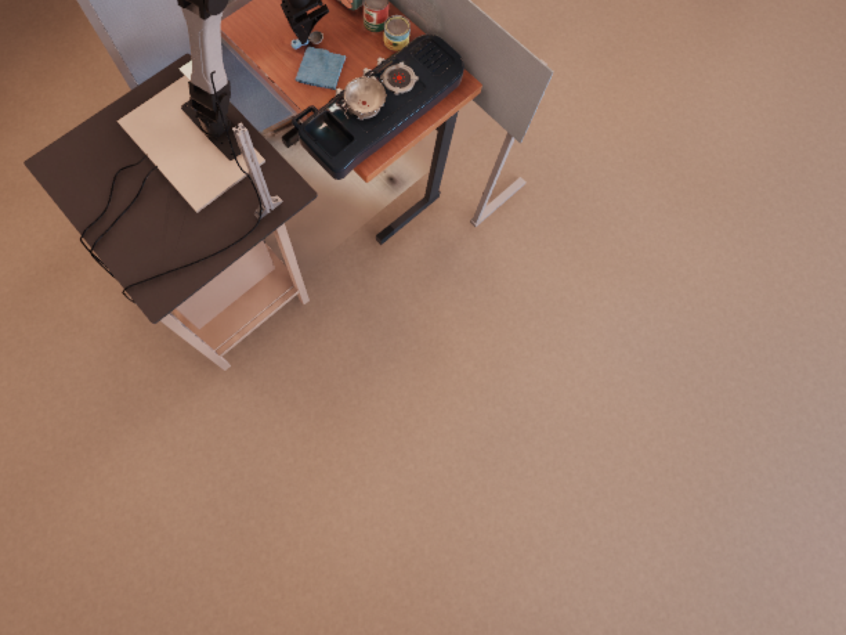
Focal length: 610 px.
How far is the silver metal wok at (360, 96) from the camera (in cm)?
142.3
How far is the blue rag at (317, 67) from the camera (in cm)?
157.1
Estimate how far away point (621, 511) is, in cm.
189.7
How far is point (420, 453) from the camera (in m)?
1.940
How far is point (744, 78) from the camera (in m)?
2.453
